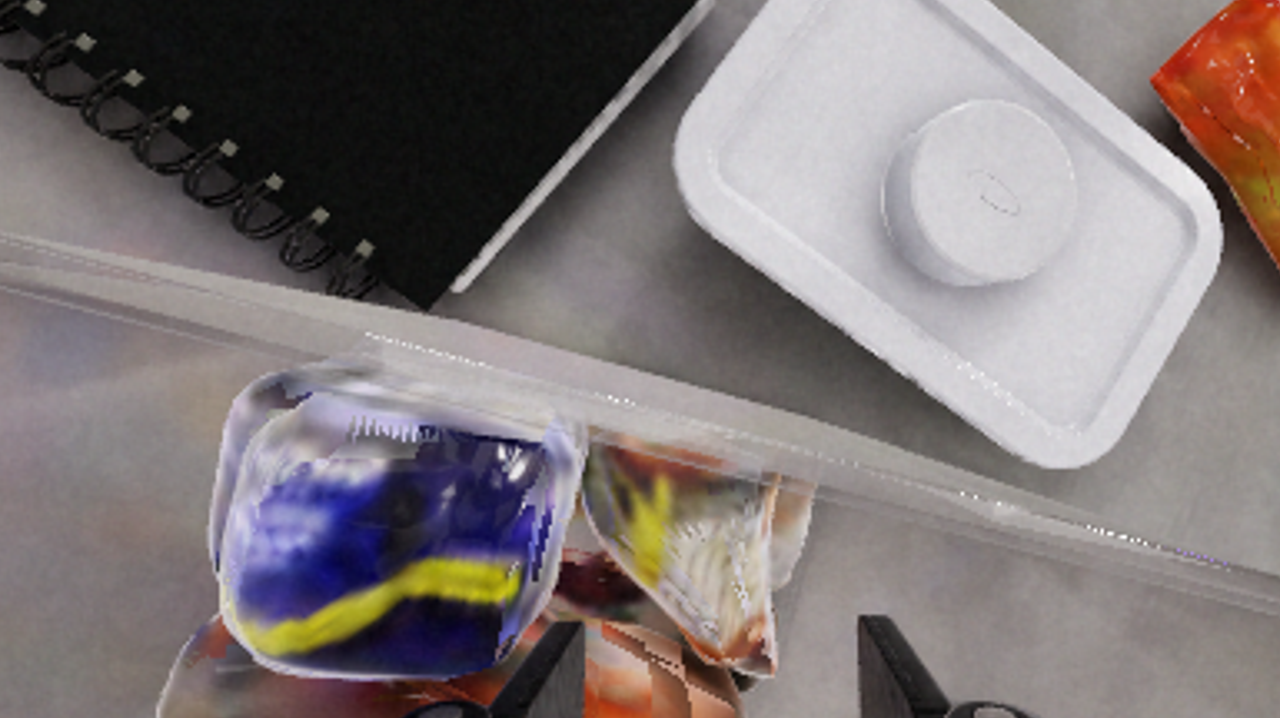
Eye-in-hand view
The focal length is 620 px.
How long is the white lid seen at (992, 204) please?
15.7 centimetres.
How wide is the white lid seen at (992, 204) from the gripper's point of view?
10.5 centimetres.
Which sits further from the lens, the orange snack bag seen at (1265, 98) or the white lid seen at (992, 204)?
The orange snack bag.
